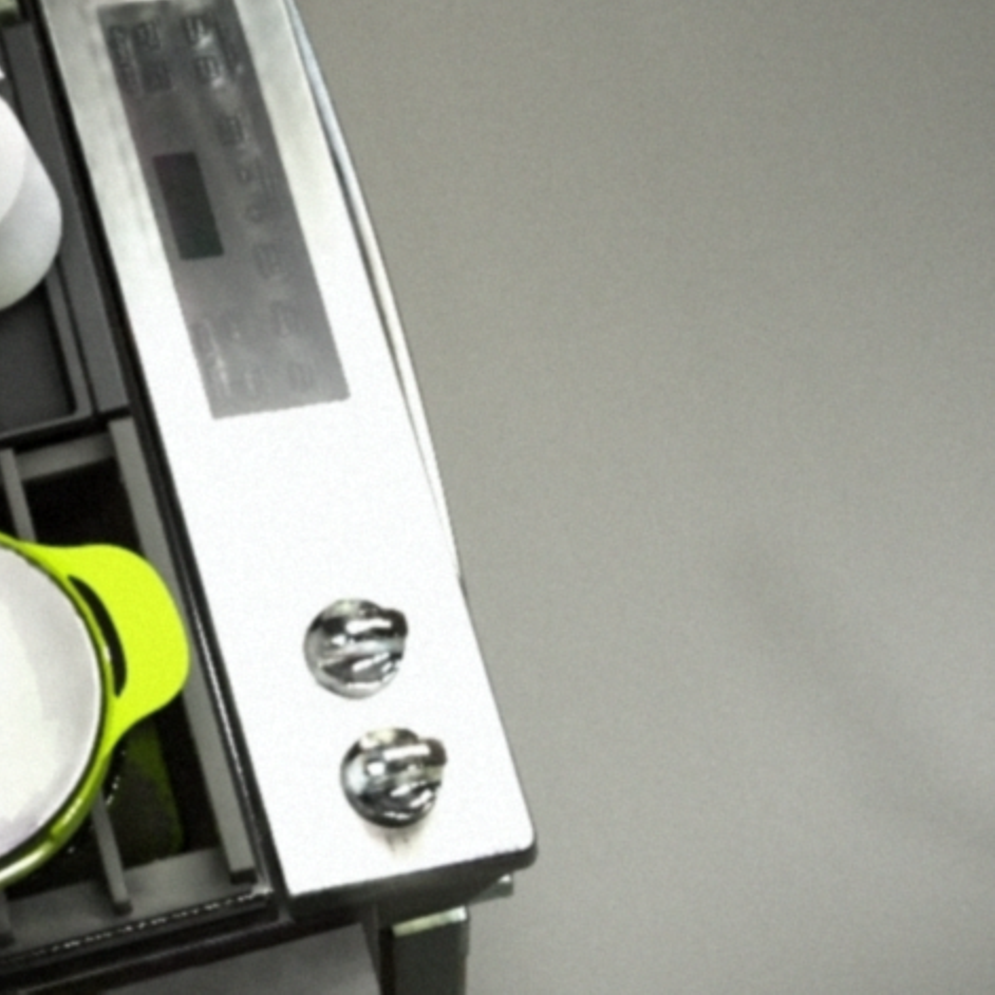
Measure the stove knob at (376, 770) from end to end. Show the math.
Real span ≈ 5.1 cm
Edge pixels: (342, 758), (439, 793)
Apparent span = √((439 - 342)² + (793 - 758)²) = 103 px
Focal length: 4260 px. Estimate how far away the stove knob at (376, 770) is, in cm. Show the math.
Depth = focal length × real span / apparent span = 4260 × 5.1 / 103 = 210.9 cm
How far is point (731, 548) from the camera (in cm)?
315.1
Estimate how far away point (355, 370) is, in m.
2.22
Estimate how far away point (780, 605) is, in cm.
313.4
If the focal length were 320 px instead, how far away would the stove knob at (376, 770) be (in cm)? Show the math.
Depth = focal length × real span / apparent span = 320 × 5.1 / 103 = 15.8 cm
